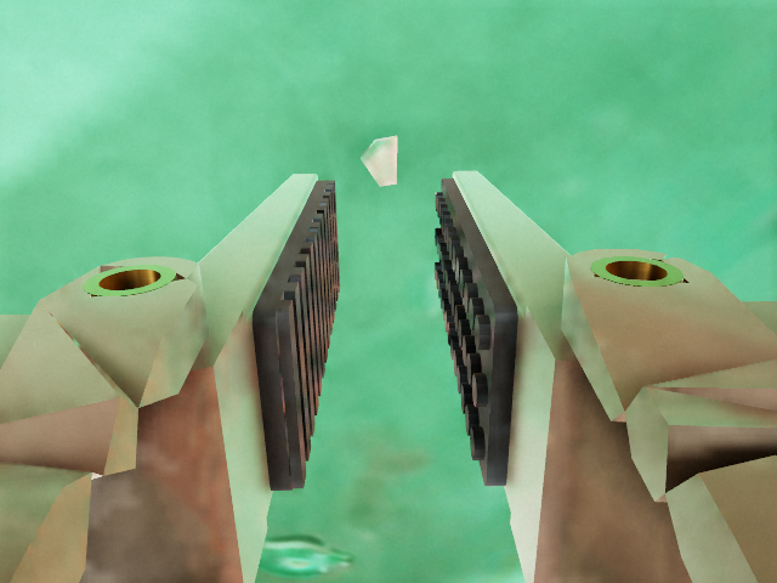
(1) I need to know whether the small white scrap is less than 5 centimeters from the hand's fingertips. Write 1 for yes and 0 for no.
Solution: 1
